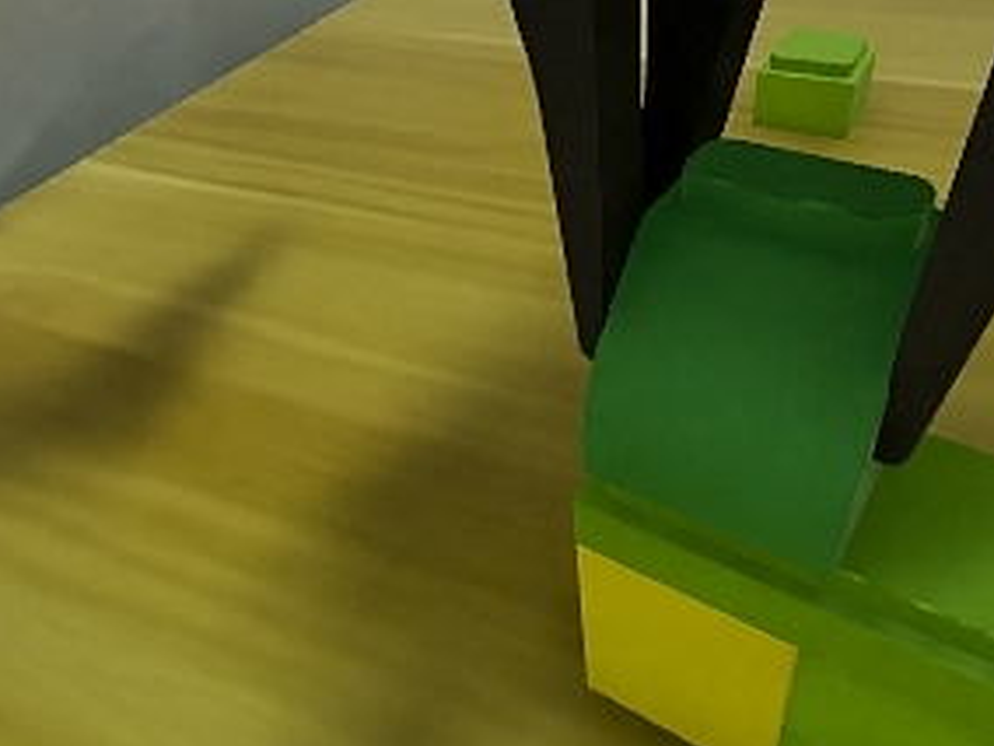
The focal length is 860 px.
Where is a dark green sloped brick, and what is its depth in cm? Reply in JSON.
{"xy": [750, 278], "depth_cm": 9.2}
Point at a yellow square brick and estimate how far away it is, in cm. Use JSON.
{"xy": [719, 681], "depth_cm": 11.9}
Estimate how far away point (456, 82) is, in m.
0.341
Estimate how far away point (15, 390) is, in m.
0.214
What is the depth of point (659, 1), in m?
0.110
